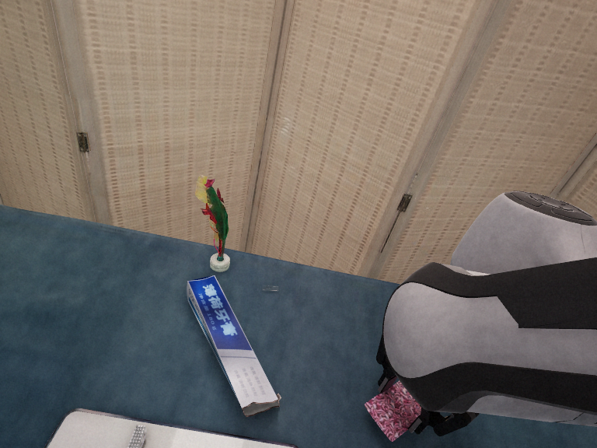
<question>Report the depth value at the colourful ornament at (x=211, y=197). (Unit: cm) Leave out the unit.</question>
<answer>57</answer>
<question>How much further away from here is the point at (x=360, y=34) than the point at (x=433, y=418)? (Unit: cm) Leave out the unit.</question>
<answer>37</answer>
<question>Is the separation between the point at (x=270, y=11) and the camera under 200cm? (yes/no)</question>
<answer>Yes</answer>
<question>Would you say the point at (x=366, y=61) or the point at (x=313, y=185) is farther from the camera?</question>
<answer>point at (x=313, y=185)</answer>
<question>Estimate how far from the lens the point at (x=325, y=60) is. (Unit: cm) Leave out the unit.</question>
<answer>87</answer>
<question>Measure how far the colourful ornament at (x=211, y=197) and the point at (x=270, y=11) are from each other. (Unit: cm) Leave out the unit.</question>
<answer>59</answer>
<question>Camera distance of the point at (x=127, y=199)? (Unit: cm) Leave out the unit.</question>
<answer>94</answer>
